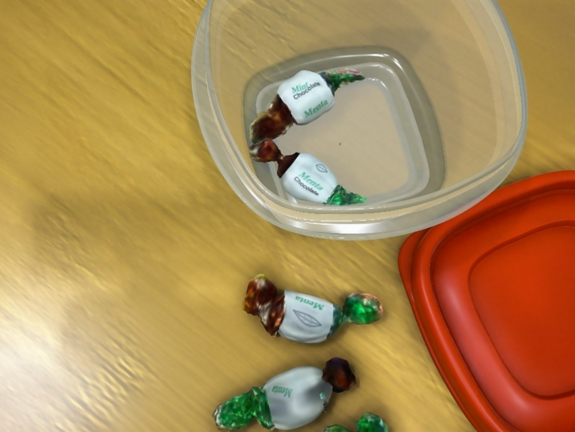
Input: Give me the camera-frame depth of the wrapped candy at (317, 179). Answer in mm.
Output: 300 mm
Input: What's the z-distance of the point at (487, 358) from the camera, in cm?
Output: 29.3 cm
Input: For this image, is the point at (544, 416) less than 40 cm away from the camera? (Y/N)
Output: Y
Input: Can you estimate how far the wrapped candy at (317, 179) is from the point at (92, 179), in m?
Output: 0.102 m
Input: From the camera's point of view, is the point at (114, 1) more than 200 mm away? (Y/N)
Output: Y
